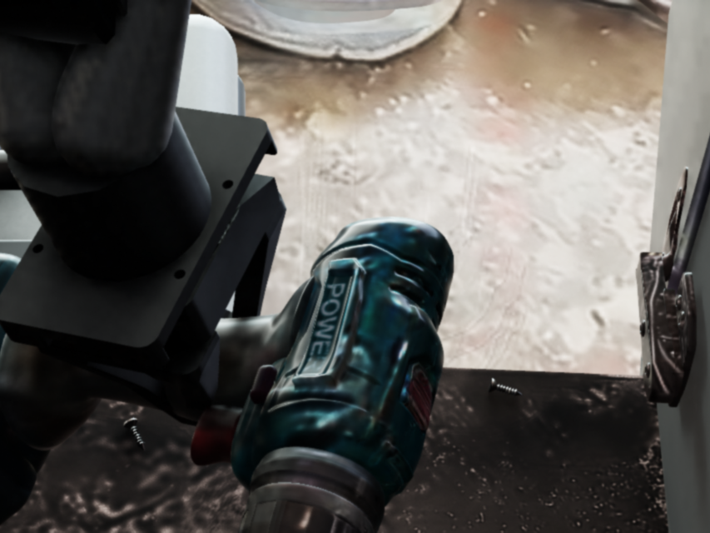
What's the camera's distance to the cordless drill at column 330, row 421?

62.1 cm

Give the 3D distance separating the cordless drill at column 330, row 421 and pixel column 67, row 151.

12.7 cm

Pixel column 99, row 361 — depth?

64.0 cm

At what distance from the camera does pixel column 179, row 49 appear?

57.3 cm

